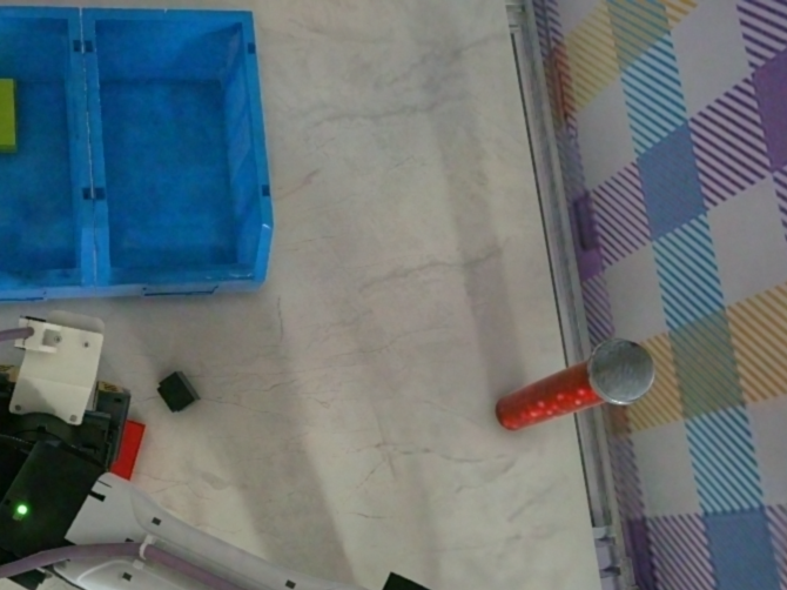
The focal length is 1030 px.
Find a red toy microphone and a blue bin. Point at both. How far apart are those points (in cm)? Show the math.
Red toy microphone: at (536, 403), depth ≈ 92.0 cm
Blue bin: at (210, 179), depth ≈ 99.3 cm
Difference in the image plane ≈ 36.6 cm
Depth difference = 99.3 - 92.0 = 7.3 cm
Straight-line distance = √(difference in the image plane² + depth difference²) = √(36.6² + 7.3²) = 37.3 cm
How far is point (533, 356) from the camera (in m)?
1.026
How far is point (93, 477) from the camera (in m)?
0.586
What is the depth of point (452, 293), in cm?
102.3
